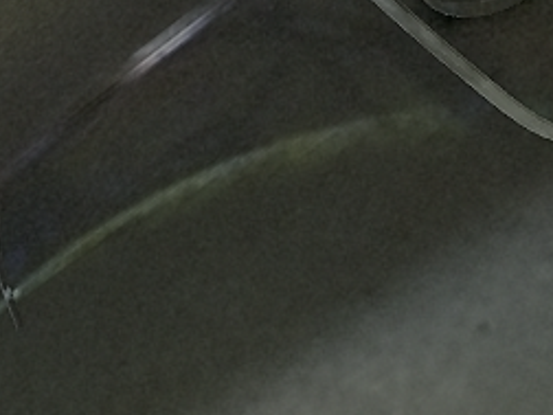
Pixel (534,60) is at a depth of 22.0 inches.
The distance from the camera to pixel (205,121) is 26.9 inches.
Pixel (494,40) lies at roughly 22.9 inches from the camera.
From the viewpoint of this photo, pixel (508,348) is 18.8 inches away.
The range from the camera to pixel (159,374) is 23.0 inches.
Pixel (358,143) appears at a camera distance of 23.5 inches.
